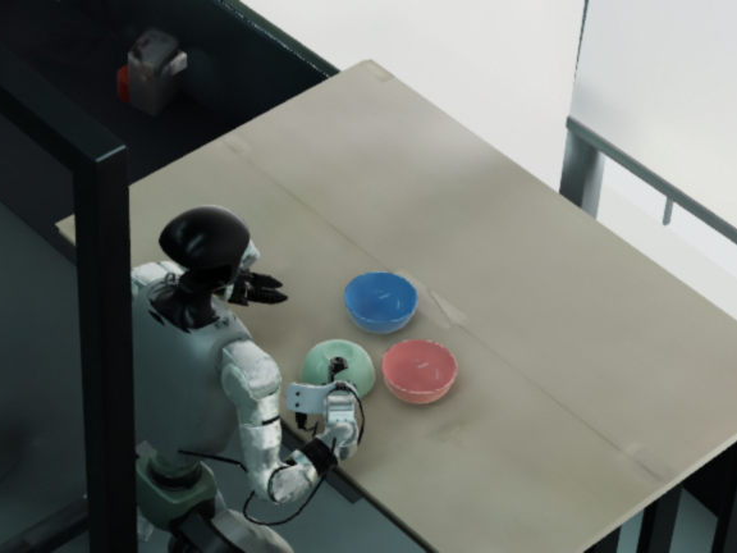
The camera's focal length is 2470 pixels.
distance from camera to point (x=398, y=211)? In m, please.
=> Its depth is about 4.71 meters.
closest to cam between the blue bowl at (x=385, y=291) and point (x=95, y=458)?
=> Point (x=95, y=458), I think.
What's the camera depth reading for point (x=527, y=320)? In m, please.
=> Roughly 4.51 meters.
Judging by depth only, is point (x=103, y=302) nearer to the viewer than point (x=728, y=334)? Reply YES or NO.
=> YES
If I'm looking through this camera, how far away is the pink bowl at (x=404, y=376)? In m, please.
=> 4.38 meters.
